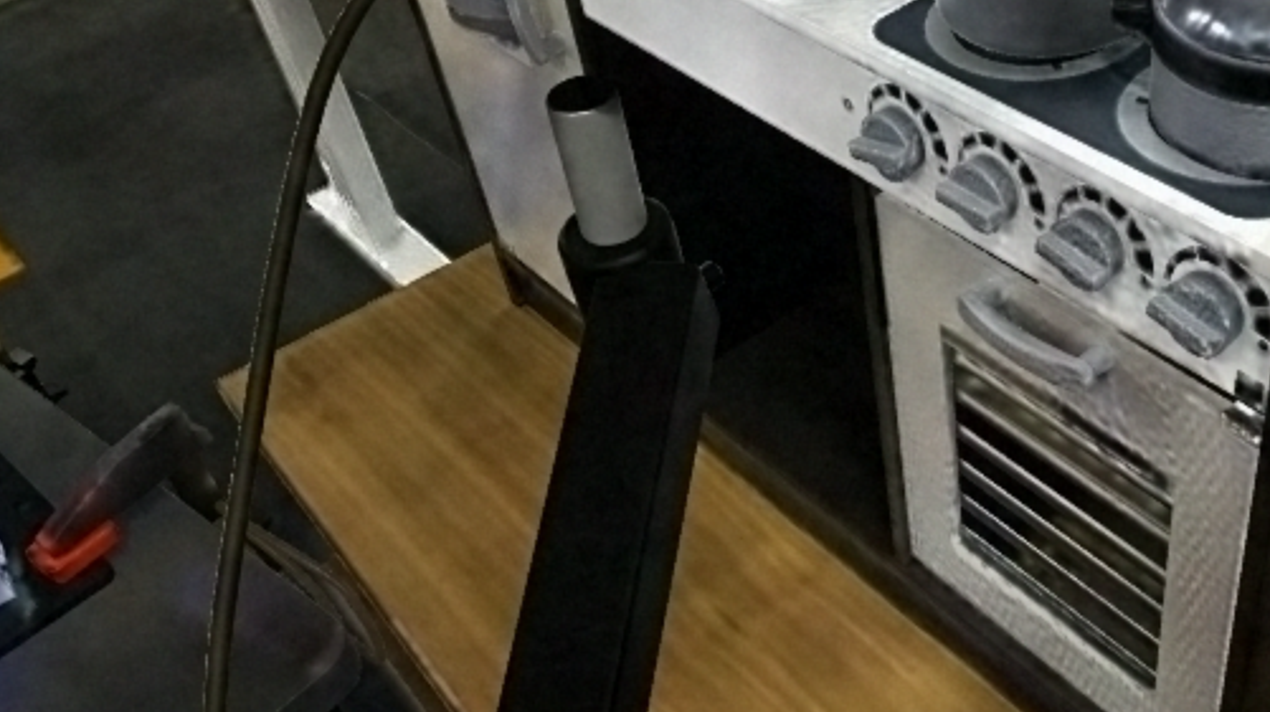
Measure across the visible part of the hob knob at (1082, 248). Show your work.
Real size ≈ 4.1 cm
Opposite edges: (1054, 220), (1112, 278)
Apparent size = sqrt((1112 - 1054)^2 + (278 - 220)^2) = 82 px
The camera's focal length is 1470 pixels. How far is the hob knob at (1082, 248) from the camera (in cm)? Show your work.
Distance from the camera = focal length * real size / apparent size = 1470 * 4.1 / 82 = 73.5 cm
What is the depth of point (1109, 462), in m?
0.834
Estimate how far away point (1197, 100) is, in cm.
62.7
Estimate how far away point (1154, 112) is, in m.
0.664
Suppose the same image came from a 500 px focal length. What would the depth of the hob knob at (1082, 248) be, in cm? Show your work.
Distance from the camera = focal length * real size / apparent size = 500 * 4.1 / 82 = 25.0 cm
